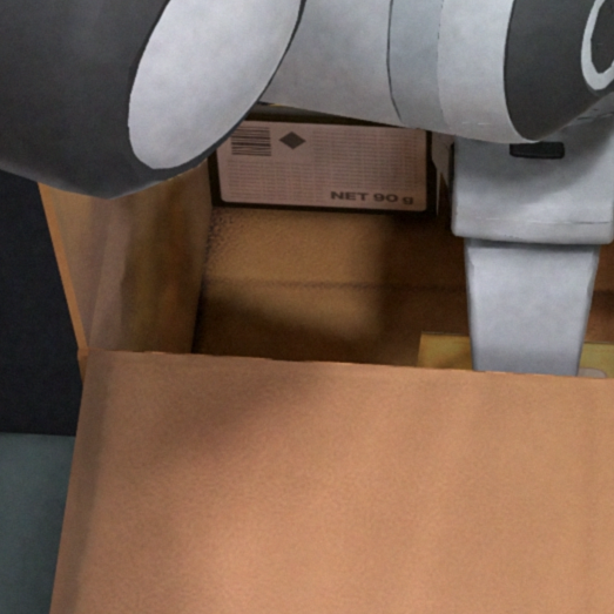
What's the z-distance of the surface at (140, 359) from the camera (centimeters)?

I'd say 109.6 cm.

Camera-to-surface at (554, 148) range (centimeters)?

Maybe 111.2 cm.

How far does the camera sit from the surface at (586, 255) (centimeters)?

Somewhere near 110.7 cm.

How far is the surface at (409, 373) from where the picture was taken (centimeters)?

Its depth is about 108.8 cm.

